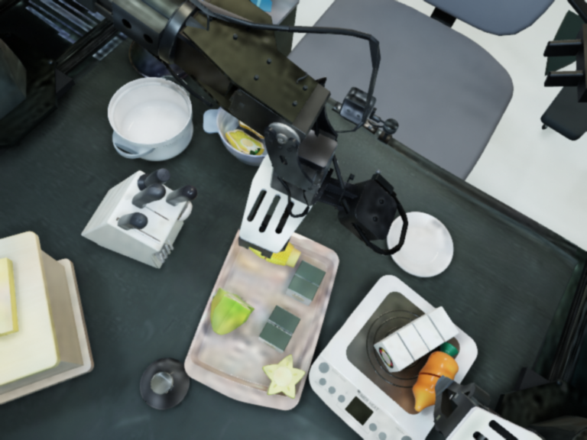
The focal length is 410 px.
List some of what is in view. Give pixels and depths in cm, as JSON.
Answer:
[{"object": "toy knife", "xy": [173, 200], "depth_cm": 46.0}, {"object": "pot", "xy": [147, 125], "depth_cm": 63.8}, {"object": "white sushi slice", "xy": [417, 347], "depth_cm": 48.2}, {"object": "wooden box", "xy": [56, 326], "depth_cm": 44.8}, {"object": "yellow star toy", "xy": [288, 380], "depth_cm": 49.0}]

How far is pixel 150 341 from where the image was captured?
52.3 cm

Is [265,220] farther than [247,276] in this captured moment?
No

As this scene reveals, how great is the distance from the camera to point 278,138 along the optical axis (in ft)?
0.993

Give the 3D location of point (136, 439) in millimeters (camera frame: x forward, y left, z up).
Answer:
(481, 183, -256)

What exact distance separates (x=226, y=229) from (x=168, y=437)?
10.59 inches

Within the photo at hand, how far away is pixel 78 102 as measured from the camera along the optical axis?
64.5cm

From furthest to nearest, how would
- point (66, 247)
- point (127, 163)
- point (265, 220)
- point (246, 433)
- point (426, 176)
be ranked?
1. point (426, 176)
2. point (127, 163)
3. point (66, 247)
4. point (246, 433)
5. point (265, 220)

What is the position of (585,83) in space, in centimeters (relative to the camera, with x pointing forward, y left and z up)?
(50.2, -35.5, 16.6)

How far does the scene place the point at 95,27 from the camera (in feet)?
2.232

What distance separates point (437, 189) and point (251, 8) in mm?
450

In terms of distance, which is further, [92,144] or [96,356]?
[92,144]

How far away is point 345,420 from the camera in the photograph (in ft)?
1.607

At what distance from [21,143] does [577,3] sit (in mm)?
1170

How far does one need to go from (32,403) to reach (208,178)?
357mm

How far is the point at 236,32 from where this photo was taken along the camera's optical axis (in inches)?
11.37

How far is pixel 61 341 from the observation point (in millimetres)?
449

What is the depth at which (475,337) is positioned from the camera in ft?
1.865
